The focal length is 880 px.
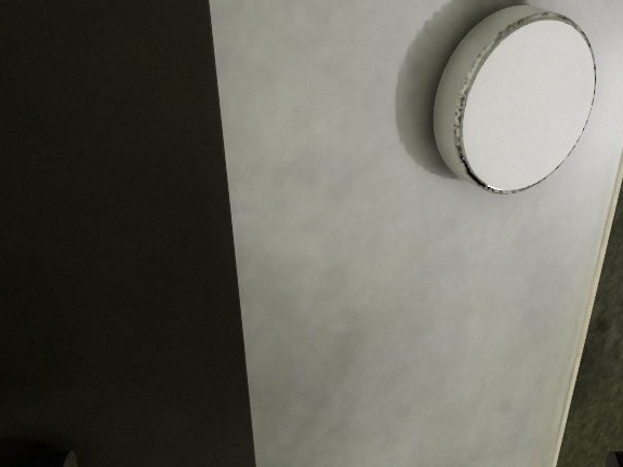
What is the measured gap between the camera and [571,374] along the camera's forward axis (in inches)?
15.53

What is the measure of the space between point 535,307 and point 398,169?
4.20 inches

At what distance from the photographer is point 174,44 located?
0.127m

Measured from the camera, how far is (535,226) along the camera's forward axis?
34.1 centimetres

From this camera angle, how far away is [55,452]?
0.143 m

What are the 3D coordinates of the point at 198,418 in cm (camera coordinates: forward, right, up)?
(15.7, -2.0, -3.3)

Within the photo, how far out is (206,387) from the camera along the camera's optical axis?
0.155 meters

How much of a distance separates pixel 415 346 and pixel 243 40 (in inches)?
5.58

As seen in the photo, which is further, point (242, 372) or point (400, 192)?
point (400, 192)

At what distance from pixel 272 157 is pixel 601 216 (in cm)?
16.3

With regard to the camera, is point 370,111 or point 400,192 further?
point 400,192

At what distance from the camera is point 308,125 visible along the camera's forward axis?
0.268 meters

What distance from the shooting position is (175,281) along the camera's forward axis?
14.3 cm

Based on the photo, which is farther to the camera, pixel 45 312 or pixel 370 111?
pixel 370 111

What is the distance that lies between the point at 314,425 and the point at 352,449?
2.5 cm

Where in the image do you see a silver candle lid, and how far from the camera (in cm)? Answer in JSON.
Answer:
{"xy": [508, 106], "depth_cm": 28.9}

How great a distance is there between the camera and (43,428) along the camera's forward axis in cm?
14.4

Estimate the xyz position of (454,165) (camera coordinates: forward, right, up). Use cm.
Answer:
(29.6, 4.8, 2.3)
